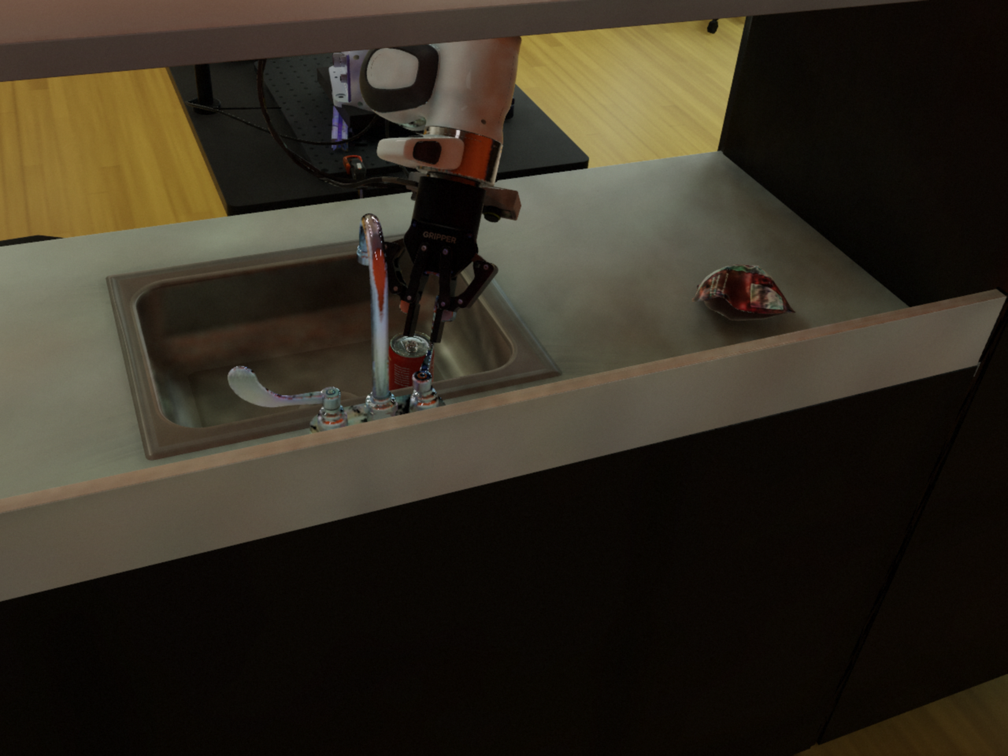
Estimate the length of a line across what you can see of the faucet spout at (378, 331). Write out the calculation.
True size ~ 19.3 cm
Endpoints: (366, 214), (386, 396)
Size in the image = sqrt((386 - 366)**2 + (396 - 214)**2) = 183 px
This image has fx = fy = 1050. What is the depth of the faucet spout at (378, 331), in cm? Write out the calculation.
Depth = focal length * true size / size in the image = 1050 * 19.3 / 183 = 110.7 cm
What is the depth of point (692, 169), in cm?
170.9
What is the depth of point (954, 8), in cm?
126.4
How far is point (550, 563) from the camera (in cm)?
122.8
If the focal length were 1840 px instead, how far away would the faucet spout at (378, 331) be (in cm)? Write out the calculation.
Depth = focal length * true size / size in the image = 1840 * 19.3 / 183 = 194.1 cm
